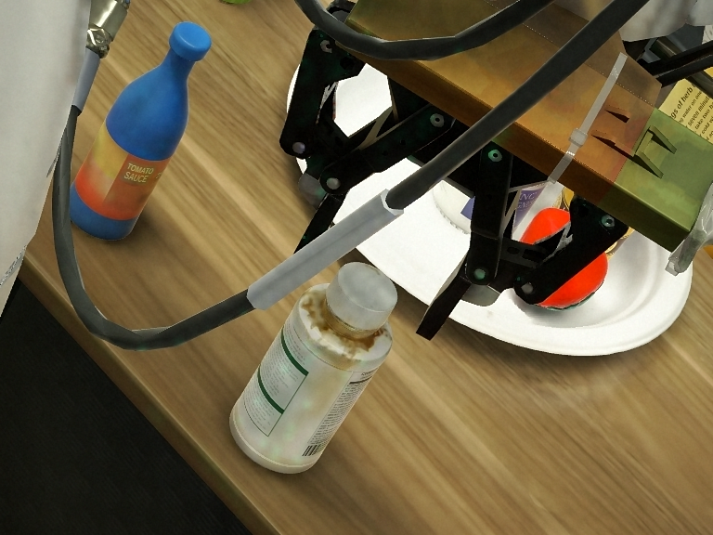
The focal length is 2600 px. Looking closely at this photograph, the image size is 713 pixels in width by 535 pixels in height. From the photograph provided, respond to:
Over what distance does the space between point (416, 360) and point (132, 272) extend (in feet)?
0.45

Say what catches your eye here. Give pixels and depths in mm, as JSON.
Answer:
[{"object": "blue bottle", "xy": [148, 129], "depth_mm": 1085}, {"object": "supplement bottle", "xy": [290, 410], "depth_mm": 1050}]

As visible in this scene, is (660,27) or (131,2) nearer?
(660,27)

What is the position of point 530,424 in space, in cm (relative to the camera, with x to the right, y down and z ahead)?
(7.8, 7.1, 116.8)

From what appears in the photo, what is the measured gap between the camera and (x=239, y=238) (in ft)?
3.83

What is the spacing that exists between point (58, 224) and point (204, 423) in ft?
1.32

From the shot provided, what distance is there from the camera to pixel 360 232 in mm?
544

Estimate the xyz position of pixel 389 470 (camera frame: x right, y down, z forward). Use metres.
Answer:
(0.014, 0.086, 1.106)

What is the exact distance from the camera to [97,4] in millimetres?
710

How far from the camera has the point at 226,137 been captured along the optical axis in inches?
47.79

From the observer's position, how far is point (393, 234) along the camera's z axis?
1.22 meters

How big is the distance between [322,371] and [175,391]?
0.08 m

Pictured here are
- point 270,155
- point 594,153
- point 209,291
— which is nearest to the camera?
point 594,153

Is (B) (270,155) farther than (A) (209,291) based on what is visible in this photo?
Yes

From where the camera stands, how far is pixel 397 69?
2.792 feet

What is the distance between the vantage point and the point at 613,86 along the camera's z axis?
0.86m

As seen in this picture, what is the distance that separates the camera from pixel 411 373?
1156 mm

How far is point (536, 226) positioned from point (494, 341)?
0.187ft
